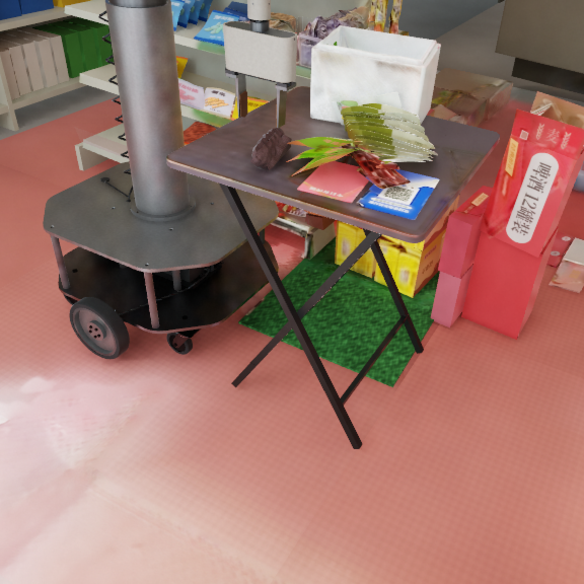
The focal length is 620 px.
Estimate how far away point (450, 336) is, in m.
2.05
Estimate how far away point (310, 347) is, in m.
1.53
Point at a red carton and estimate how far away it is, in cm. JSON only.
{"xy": [504, 309], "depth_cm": 202.9}
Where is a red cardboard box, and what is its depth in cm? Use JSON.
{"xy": [522, 211], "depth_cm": 181.0}
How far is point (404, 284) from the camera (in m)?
2.19
